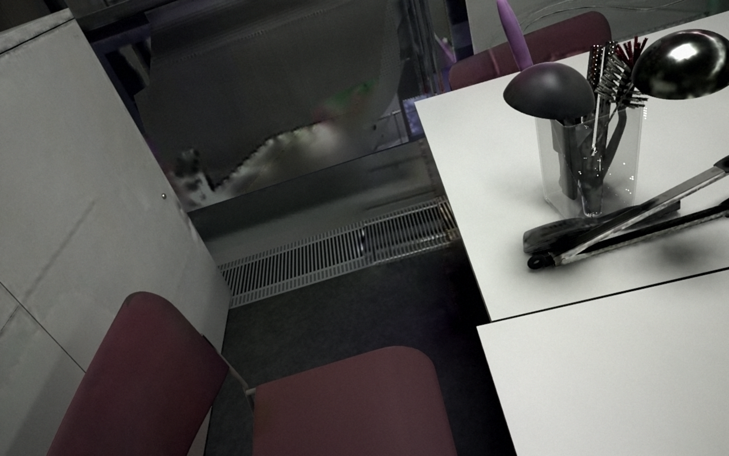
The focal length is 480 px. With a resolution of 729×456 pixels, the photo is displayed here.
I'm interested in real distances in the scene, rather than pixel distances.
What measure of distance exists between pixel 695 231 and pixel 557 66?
0.307 metres

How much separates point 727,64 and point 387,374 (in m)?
0.697

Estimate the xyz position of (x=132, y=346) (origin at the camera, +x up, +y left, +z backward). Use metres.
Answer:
(-0.184, 0.360, -0.747)

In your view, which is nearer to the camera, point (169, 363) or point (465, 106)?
point (169, 363)

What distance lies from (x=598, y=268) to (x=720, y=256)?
0.133 meters

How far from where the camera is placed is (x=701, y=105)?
0.834m

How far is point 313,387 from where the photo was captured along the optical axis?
3.079ft

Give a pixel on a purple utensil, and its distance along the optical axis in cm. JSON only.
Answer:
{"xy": [519, 55], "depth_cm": 62.2}

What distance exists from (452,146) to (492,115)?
0.453ft

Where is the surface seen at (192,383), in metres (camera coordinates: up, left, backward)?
(-0.277, 0.306, -0.856)

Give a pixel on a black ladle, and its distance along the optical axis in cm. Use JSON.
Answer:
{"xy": [540, 90], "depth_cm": 48.0}

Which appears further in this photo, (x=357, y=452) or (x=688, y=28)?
(x=688, y=28)

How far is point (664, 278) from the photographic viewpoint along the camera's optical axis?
568 millimetres

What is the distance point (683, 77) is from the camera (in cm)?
43.6

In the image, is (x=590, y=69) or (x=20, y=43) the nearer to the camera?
(x=590, y=69)

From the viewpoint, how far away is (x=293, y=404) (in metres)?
0.926

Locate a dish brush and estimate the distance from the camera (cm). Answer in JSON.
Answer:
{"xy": [605, 90], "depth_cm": 56.9}

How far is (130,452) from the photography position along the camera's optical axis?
68.3cm

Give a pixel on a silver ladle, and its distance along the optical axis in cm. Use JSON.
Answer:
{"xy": [704, 66], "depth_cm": 42.9}

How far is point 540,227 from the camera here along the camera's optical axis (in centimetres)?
65.5

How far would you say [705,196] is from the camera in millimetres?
656
